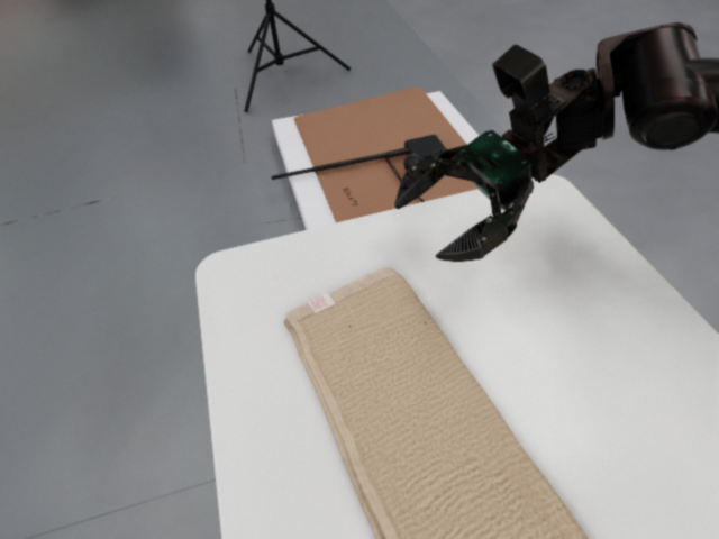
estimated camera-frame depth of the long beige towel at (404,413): 0.45 metres.
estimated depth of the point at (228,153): 2.05 metres.
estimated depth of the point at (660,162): 1.91 metres.
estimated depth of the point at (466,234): 0.48 metres.
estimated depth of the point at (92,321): 1.48 metres.
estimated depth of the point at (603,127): 0.48 metres.
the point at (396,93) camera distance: 2.14 metres.
